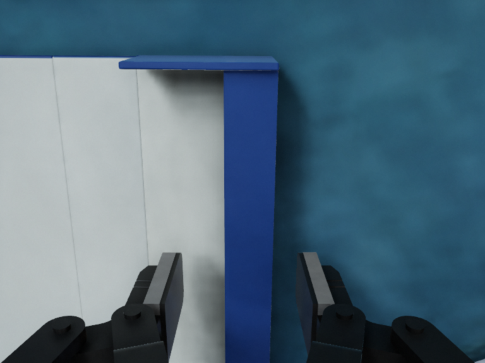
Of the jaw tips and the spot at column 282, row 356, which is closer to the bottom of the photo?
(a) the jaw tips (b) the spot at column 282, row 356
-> b
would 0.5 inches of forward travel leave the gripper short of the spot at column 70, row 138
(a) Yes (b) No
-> a
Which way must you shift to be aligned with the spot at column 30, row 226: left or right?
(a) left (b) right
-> a
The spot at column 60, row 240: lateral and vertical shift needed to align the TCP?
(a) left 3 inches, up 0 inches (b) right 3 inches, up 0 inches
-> a
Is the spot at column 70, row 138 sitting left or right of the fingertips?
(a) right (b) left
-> b
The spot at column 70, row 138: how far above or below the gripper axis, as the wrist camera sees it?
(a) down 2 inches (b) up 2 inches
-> b
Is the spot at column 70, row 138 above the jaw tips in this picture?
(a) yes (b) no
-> a
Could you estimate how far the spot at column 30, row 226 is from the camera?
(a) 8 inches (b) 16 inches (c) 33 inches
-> a
